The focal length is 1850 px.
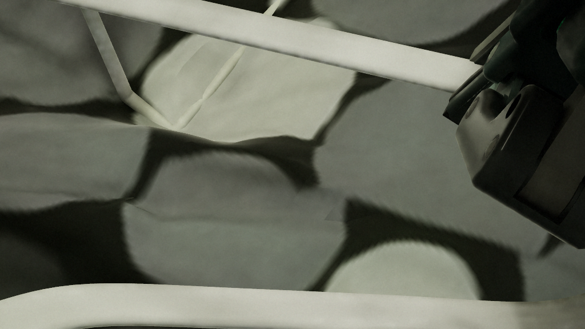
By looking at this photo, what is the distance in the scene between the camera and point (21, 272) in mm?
694

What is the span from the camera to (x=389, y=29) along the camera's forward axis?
779 millimetres

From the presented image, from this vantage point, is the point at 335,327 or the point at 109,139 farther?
the point at 109,139

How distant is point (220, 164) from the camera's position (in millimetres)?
711

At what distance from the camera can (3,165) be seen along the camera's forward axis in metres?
0.712

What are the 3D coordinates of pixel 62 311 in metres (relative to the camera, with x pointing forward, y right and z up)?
(0.462, -0.057, -0.037)

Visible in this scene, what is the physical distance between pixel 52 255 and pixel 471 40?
0.667 ft

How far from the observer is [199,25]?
0.504 meters

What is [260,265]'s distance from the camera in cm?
69.3

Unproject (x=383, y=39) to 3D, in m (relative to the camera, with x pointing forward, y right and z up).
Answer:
(0.777, 0.038, 0.053)

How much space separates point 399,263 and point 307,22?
0.135 metres

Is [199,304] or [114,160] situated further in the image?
[114,160]

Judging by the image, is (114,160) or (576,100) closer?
(576,100)

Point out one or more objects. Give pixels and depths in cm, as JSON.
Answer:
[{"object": "white wire rack", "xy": [89, 17], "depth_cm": 72.7}]

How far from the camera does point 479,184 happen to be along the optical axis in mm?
364

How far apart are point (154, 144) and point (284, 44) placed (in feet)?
0.752

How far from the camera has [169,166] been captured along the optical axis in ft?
2.339

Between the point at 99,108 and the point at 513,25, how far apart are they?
15.26 inches
